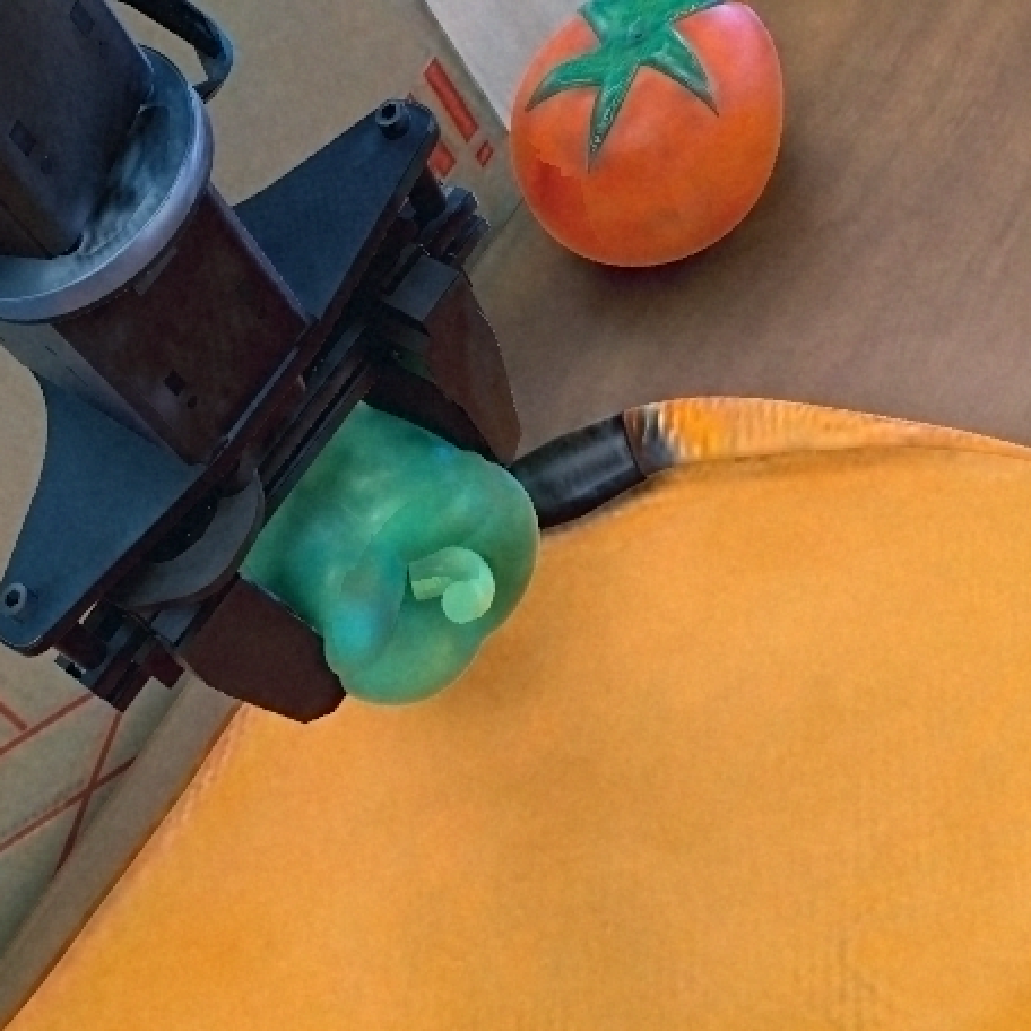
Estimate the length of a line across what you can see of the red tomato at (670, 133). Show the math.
Real size ≈ 5.7 cm
Edges: (510, 133), (781, 133)
Size in the image = 781 - 510 = 271 px
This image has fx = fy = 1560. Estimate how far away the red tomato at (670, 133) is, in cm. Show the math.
Depth = focal length · real size / size in the image = 1560 · 5.7 / 271 = 32.8 cm
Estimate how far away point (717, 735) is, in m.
0.291
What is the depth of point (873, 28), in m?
0.362
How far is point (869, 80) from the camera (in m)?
0.355
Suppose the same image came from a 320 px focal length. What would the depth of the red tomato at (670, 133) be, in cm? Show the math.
Depth = focal length · real size / size in the image = 320 · 5.7 / 271 = 6.7 cm
